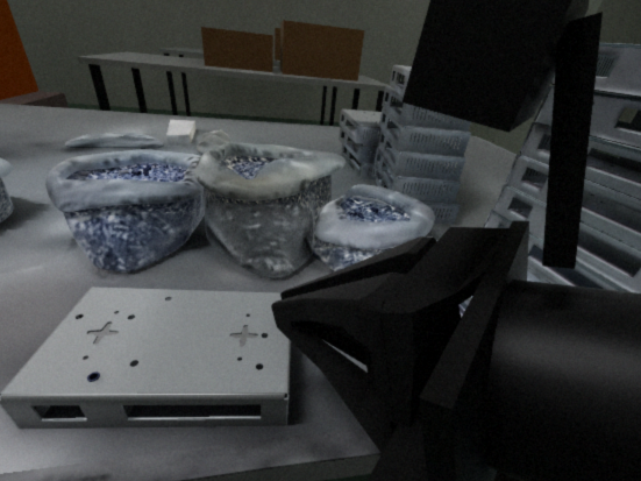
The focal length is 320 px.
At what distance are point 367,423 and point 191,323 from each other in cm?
12.7

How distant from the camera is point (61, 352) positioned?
0.169 metres

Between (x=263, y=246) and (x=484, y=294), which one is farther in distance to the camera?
(x=263, y=246)

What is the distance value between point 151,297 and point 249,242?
0.292 feet

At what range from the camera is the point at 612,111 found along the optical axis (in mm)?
220

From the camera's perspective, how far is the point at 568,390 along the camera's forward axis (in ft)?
0.223

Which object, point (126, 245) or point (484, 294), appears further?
point (126, 245)

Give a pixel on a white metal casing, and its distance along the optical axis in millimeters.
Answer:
(171, 393), 155 millimeters

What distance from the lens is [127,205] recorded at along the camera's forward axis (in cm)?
27.1

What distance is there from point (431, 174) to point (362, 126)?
15.3cm

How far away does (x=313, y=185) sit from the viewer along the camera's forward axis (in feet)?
1.078

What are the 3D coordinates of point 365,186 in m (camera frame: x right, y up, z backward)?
(0.052, 0.063, -0.376)

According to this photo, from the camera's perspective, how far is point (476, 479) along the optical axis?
0.241 ft

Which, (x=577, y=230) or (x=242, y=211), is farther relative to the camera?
(x=242, y=211)

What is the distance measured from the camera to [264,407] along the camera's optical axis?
6.38 inches

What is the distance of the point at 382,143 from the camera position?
0.482 metres

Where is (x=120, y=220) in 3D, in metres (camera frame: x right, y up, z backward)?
(-0.169, 0.016, -0.268)
